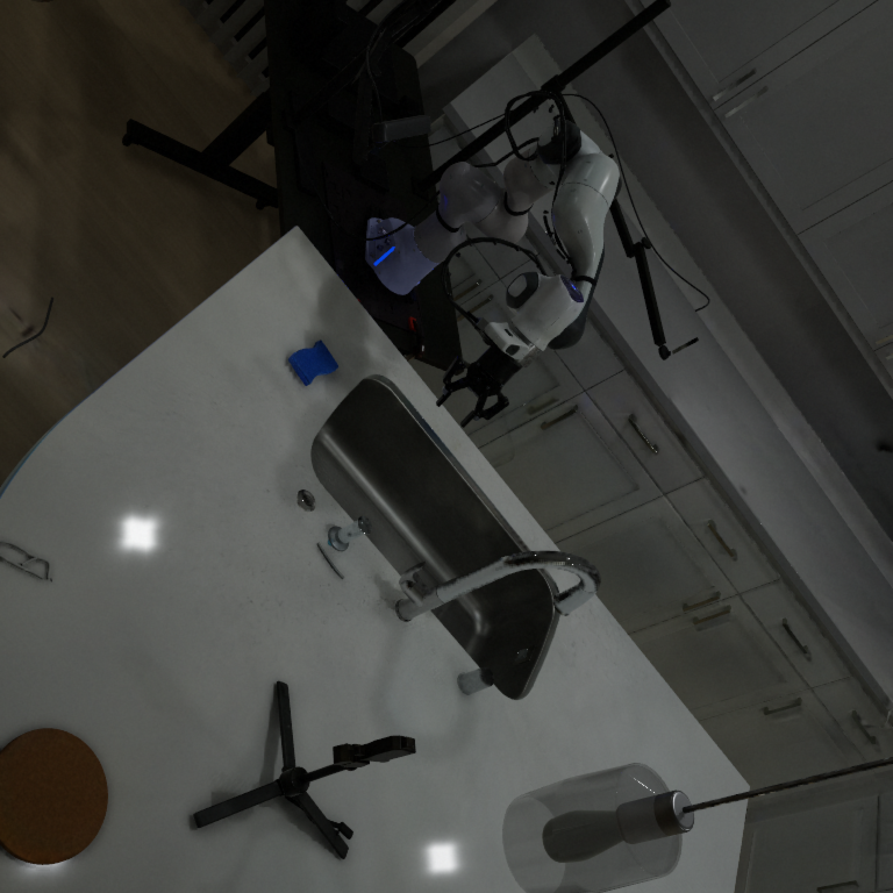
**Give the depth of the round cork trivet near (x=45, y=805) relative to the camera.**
About 148 centimetres

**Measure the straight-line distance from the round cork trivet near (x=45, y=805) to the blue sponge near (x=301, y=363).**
About 103 centimetres

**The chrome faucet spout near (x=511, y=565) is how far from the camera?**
About 200 centimetres

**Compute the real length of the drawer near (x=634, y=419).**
About 47 centimetres

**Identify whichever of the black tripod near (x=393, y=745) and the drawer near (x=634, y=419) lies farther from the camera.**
The drawer

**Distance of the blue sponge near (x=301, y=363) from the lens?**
About 223 centimetres

